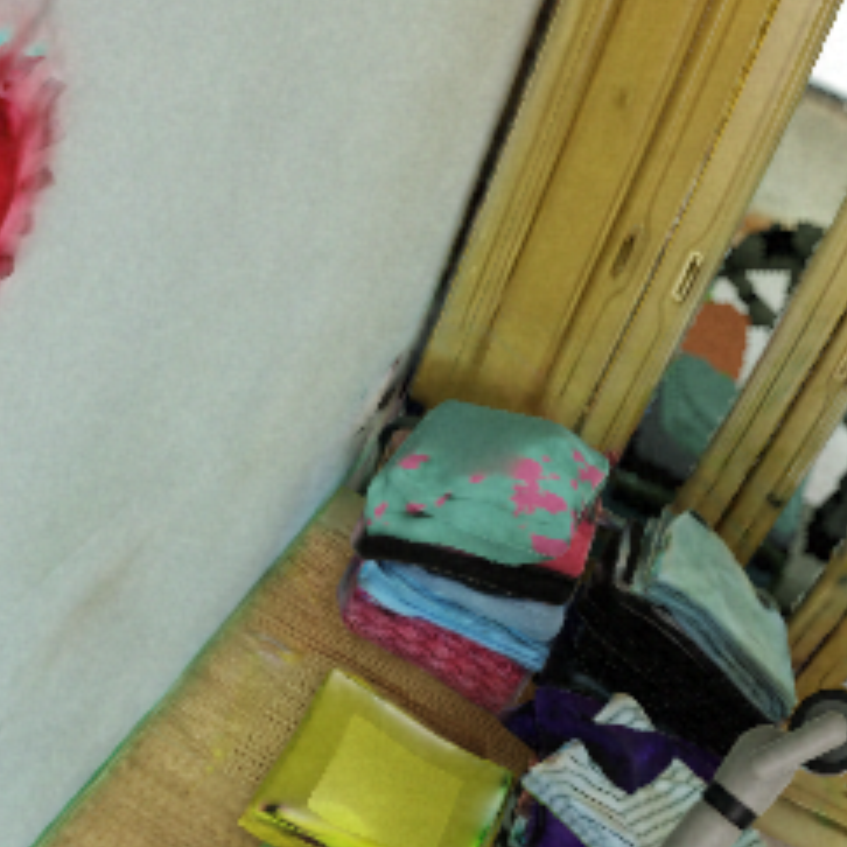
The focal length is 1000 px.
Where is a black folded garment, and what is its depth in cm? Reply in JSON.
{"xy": [484, 568], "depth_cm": 140.9}
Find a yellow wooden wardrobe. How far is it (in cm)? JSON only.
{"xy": [575, 159], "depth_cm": 147.9}
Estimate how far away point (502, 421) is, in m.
1.514
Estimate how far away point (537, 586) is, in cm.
142.6
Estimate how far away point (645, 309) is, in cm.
153.7
